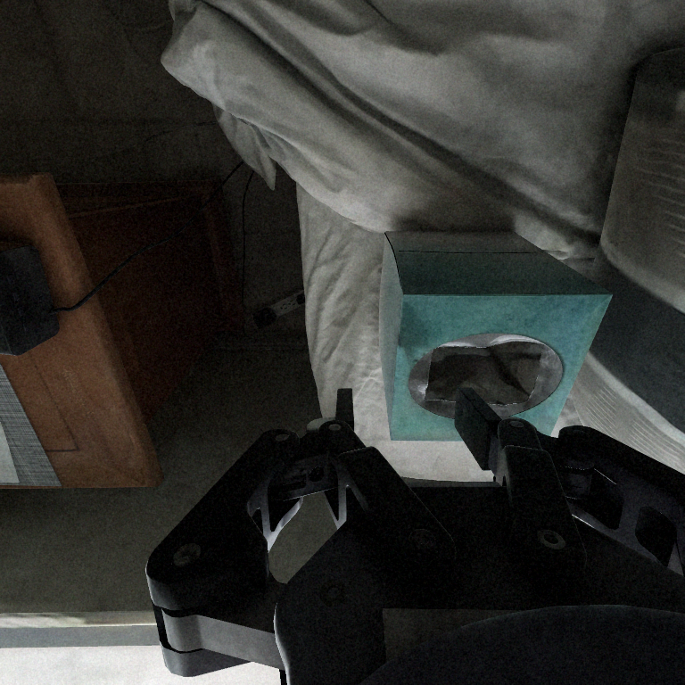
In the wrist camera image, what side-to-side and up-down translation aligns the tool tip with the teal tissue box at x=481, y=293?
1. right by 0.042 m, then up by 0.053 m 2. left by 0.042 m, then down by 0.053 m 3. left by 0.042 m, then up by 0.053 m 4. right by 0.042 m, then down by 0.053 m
1.
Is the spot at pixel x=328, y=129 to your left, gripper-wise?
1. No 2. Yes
2.
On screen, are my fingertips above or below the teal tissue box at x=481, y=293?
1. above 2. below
2.
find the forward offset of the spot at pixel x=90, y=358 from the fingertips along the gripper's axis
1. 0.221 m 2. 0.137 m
1.
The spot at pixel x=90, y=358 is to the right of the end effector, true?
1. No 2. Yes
1.
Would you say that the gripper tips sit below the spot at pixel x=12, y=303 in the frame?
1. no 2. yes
2.
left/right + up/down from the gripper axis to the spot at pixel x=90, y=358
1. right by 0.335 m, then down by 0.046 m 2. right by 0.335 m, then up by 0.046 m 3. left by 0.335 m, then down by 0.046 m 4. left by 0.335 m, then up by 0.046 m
3.
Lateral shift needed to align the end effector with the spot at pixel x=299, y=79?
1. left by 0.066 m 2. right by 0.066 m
1.
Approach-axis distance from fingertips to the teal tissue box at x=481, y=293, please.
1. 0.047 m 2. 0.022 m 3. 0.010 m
2.
